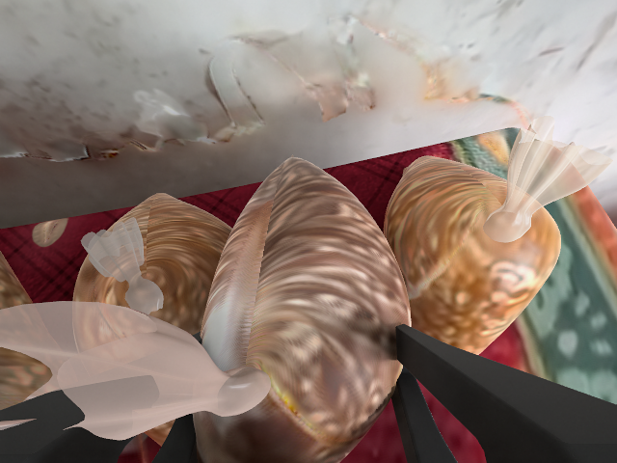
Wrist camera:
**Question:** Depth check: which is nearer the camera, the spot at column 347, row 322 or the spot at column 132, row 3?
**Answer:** spot at column 347, row 322

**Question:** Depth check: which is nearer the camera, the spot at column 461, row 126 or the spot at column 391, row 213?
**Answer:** spot at column 391, row 213

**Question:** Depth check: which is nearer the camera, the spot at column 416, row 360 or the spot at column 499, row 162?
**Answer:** spot at column 416, row 360

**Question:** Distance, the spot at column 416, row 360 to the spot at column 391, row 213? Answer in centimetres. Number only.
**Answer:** 7.2

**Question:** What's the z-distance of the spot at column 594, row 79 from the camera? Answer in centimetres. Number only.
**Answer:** 30.8

